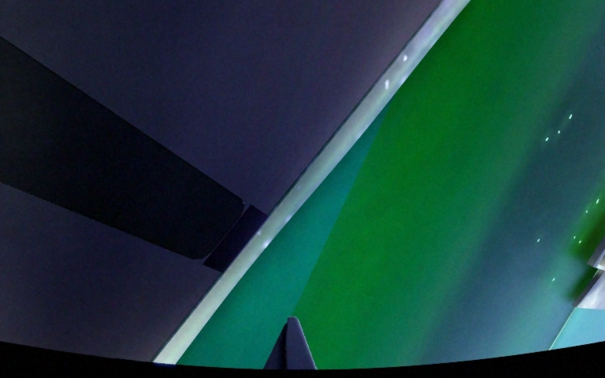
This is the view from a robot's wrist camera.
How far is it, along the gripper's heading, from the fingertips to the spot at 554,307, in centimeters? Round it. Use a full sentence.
In the gripper's forward direction, the gap from the tips to the spot at 554,307 measures 23 cm.
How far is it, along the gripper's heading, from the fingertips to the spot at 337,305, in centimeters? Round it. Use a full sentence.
In the gripper's forward direction, the gap from the tips to the spot at 337,305 measures 7 cm.
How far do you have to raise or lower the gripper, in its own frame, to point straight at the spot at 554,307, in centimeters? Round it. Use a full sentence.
For the arm to point straight at the spot at 554,307, its up/down shift in the gripper frame is 20 cm down.
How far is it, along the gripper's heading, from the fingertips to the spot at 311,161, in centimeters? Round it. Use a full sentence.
In the gripper's forward direction, the gap from the tips to the spot at 311,161 measures 4 cm.
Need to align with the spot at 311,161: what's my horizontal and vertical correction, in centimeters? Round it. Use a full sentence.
Getting the TCP in line with the spot at 311,161 takes 1 cm to the right and 5 cm up.
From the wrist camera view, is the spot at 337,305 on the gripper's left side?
no
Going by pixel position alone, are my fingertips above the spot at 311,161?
No.
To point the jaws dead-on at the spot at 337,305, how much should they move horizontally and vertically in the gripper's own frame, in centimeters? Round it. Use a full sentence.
The alignment correction needed for the spot at 337,305 in the gripper's own frame is 2 cm to the right and 5 cm down.
